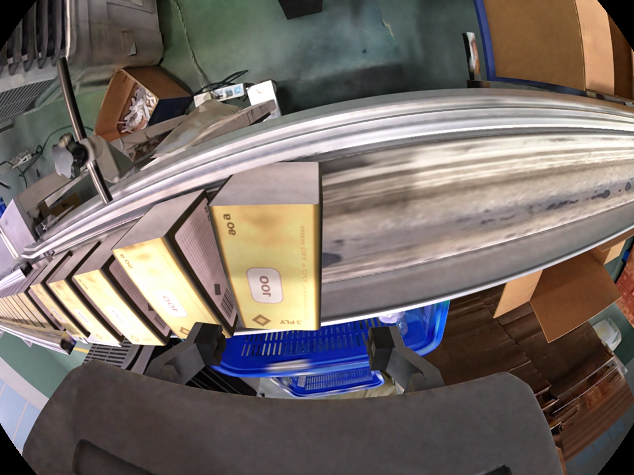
Along the camera's viewing axis, pixel [550, 349] is 0.83 metres out.
Looking through the camera, the blue basket near [249, 366] is about 0.73 metres away.
Out of the clamp near [71, 164] and pixel [34, 221], closest to the camera is the clamp near [71, 164].
The camera is separated from the gold box near [281, 210] by 0.14 metres.
